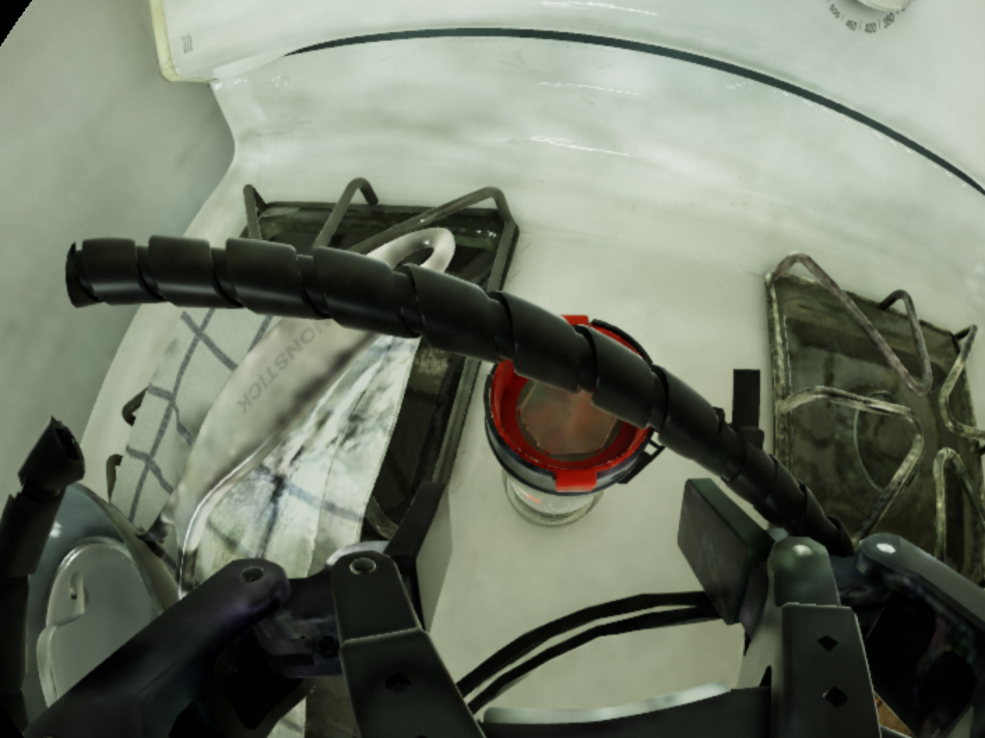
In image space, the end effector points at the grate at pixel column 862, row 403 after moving up.
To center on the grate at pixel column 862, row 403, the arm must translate right.
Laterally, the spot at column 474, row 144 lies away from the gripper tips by five centimetres to the left.
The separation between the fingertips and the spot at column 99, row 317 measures thirty-nine centimetres.
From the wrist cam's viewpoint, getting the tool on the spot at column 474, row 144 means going up.
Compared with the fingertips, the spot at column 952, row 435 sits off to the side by thirty-three centimetres to the right.
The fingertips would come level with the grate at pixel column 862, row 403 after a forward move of seven centimetres.
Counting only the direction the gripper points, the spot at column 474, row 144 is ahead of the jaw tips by twenty centimetres.
